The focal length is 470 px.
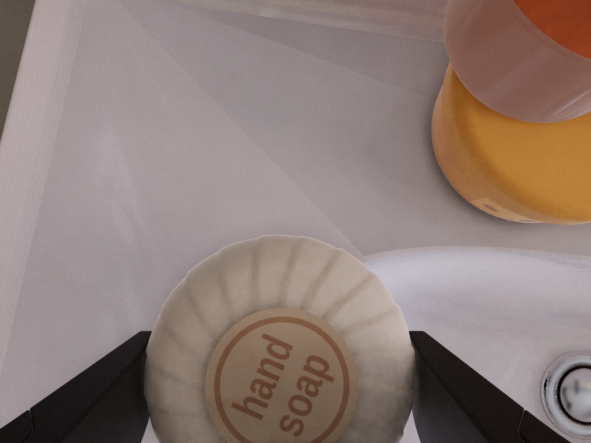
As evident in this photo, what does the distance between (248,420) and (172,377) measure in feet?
0.057

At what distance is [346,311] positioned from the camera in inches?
3.74

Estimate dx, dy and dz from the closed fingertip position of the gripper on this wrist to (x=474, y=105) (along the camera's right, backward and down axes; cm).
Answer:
(5.5, -1.5, -6.4)

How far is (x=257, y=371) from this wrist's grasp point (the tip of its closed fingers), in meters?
0.026

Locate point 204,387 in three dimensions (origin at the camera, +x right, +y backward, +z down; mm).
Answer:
(-18, -92, 32)

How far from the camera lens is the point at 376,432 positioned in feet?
0.306

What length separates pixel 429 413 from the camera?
98mm

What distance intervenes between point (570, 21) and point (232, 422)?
0.097 metres

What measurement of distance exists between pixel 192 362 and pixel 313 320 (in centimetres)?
2.5

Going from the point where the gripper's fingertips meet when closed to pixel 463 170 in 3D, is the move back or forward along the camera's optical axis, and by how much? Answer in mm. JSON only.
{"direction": "forward", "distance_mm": 29}

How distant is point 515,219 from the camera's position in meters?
0.158

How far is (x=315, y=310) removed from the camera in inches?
3.71

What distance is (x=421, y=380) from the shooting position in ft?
0.331

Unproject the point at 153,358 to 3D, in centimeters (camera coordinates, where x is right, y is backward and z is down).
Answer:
(-2.9, -9.6, 2.8)

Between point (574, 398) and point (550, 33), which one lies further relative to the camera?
point (574, 398)

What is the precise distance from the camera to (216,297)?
0.312 feet

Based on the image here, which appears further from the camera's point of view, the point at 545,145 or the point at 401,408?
the point at 545,145

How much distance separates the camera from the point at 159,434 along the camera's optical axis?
96mm

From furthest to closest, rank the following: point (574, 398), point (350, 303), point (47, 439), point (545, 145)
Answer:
point (574, 398), point (545, 145), point (350, 303), point (47, 439)

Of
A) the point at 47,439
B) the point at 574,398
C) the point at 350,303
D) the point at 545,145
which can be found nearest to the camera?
the point at 47,439

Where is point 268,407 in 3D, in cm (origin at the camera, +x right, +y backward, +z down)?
(-0.5, -9.0, 3.6)

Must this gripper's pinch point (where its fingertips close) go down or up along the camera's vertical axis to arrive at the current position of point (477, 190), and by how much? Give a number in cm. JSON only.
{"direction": "up", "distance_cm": 4.2}

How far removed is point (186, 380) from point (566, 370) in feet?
0.945

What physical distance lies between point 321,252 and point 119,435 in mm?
54

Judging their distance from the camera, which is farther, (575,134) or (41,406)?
(575,134)

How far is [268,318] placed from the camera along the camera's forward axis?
9.2cm
